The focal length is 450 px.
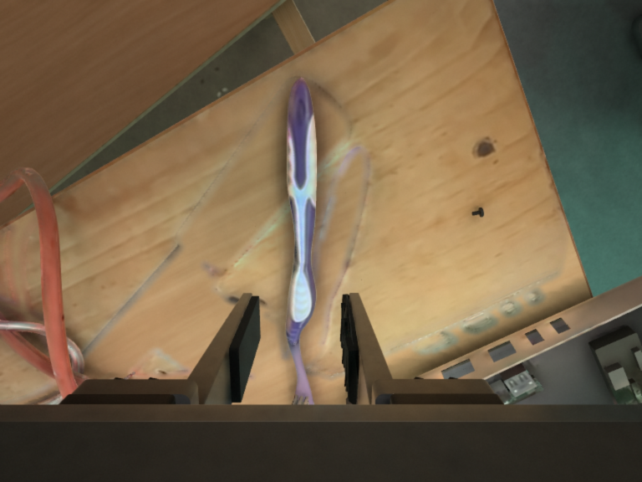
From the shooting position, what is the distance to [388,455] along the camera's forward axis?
0.073 m

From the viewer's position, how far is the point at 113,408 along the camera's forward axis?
86 millimetres

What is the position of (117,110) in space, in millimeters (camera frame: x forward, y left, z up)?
(515, 234, 150)

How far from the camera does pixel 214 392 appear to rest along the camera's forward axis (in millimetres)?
118

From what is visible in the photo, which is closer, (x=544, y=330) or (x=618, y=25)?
(x=544, y=330)

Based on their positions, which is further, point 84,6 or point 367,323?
point 84,6

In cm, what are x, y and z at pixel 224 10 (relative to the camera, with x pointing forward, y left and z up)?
(47.3, 10.2, 24.4)

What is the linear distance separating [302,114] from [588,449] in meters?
0.149

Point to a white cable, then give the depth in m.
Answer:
(34, 328), 0.224 m

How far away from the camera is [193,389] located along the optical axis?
0.327 ft

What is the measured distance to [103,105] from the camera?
51.2 cm

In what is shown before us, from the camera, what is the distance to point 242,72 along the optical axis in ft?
2.872

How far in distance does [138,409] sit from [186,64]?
1.580 ft

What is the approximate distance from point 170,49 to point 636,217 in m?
0.579

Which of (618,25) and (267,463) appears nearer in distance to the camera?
(267,463)

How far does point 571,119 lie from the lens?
0.496 m

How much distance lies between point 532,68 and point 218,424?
512 millimetres

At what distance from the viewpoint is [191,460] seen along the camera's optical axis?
0.072 m
